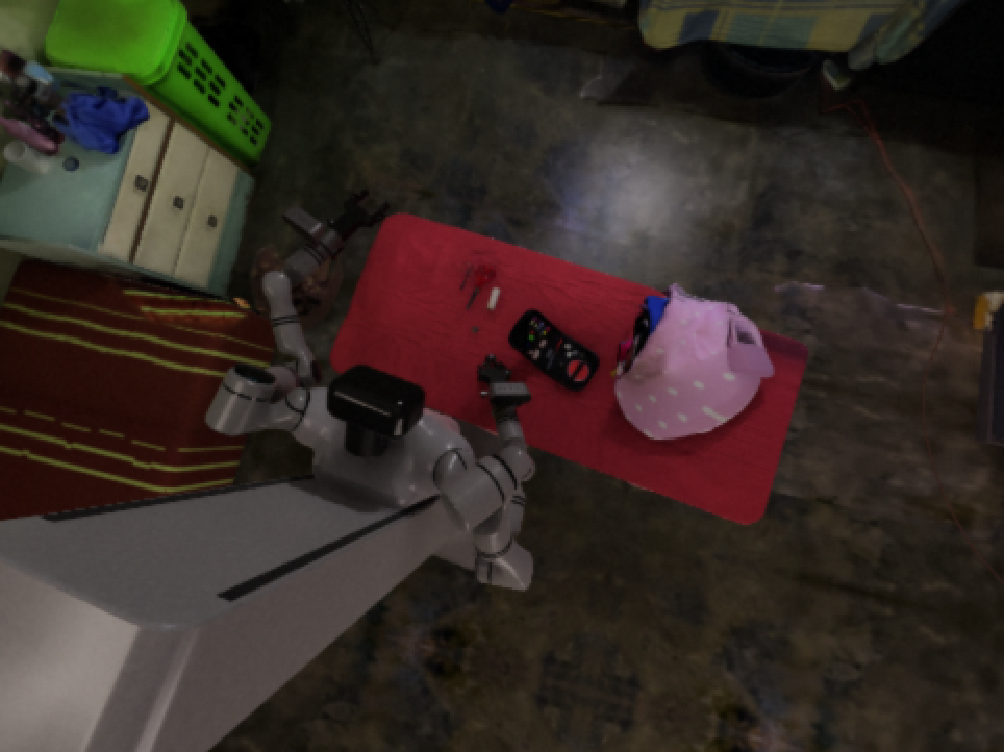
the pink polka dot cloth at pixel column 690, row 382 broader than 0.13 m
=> Yes
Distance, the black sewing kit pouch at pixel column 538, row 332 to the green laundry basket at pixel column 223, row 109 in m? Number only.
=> 1.82
